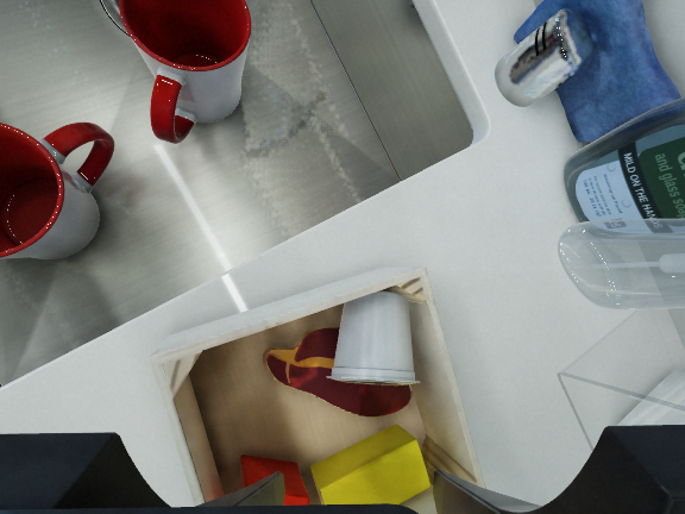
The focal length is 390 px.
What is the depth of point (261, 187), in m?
0.401
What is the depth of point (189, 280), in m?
0.373
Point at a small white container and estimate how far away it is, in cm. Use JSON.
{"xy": [382, 320], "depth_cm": 20.1}
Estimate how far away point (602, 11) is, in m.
0.251
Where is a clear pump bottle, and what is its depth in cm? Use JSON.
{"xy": [641, 264], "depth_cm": 24.4}
